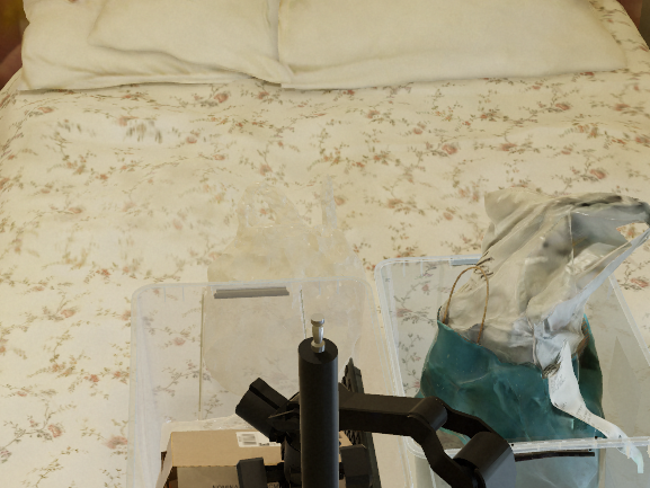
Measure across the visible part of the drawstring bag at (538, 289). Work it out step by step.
Physical span ≈ 29.3 cm
Edge pixels: (510, 362), (576, 192)
Span in pixels = √((576 − 510)² + (362 − 192)²) = 182 px
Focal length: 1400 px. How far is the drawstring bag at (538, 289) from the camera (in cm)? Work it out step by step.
Distance = focal length × physical span ÷ span in pixels = 1400 × 29.3 ÷ 182 = 225.4 cm
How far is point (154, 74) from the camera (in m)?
3.352
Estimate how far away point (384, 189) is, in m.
3.006
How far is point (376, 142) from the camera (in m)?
3.117
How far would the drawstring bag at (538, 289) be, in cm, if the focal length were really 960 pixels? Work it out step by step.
Distance = focal length × physical span ÷ span in pixels = 960 × 29.3 ÷ 182 = 154.5 cm
